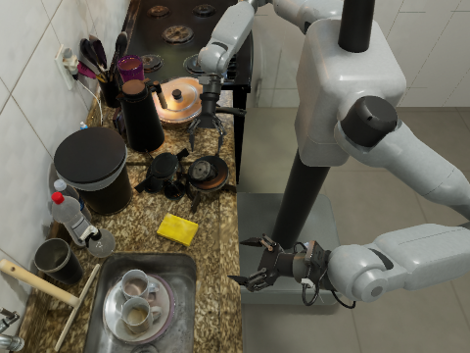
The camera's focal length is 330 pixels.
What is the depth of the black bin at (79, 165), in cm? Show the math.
True size ~ 21.1 cm
Edge pixels: (54, 167), (125, 143)
Size in the image = sqrt((125 - 54)**2 + (167 - 143)**2) = 75 px
Distance = focal length * true size / size in the image = 330 * 21.1 / 75 = 92.8 cm
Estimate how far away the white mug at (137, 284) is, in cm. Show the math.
True size ~ 12.5 cm
Edge pixels: (121, 284), (159, 284)
Size in the image = 159 - 121 = 38 px
Distance = focal length * true size / size in the image = 330 * 12.5 / 38 = 108.6 cm
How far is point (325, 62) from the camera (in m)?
0.815
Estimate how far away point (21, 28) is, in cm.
88.0
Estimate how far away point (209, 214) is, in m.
1.134
